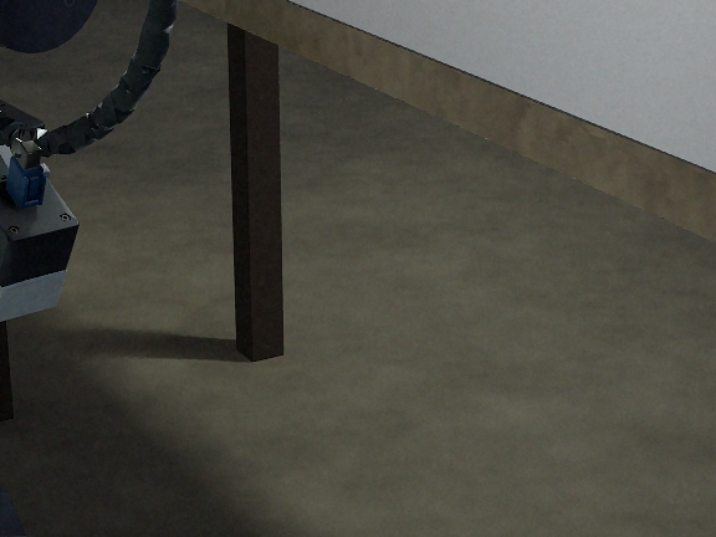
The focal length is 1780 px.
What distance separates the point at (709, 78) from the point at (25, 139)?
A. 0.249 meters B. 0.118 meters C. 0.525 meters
A.
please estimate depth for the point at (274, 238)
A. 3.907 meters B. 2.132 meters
B.
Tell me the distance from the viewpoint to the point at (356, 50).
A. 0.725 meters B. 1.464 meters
A.
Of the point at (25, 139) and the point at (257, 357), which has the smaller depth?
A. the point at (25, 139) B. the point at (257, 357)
A.
